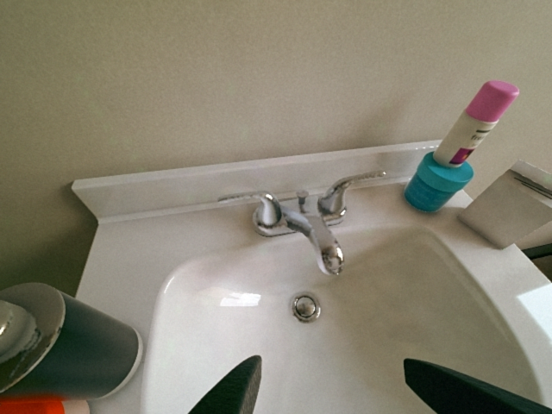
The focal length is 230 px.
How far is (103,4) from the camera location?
0.19 metres

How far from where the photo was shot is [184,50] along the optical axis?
8.97 inches

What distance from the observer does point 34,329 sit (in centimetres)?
14.2

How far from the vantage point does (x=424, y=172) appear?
1.126ft

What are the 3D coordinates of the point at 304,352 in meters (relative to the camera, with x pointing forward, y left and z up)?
(0.365, -0.045, -0.228)

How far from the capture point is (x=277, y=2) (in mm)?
215

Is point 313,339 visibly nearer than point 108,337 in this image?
No

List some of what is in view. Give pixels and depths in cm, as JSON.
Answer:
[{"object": "faucet handle", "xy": [336, 202], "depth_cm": 33.4}, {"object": "white container", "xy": [463, 144], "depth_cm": 30.6}, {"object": "white box", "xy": [500, 212], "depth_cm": 32.3}, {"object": "teal blue container", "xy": [419, 190], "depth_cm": 36.2}, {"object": "soap dispenser", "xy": [65, 334], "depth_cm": 15.1}]

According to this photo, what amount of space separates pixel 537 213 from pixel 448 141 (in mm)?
136

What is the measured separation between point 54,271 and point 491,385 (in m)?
0.64

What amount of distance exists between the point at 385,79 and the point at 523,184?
0.22 m

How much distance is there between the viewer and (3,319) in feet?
0.43

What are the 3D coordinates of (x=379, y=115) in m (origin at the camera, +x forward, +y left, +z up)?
(0.339, -0.151, 0.134)

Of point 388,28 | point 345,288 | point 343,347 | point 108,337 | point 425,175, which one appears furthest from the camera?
point 345,288

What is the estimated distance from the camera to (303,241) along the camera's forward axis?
0.36m

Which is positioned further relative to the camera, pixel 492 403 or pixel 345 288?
pixel 345 288

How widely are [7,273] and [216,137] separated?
49.1cm

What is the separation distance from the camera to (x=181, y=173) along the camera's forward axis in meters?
0.32
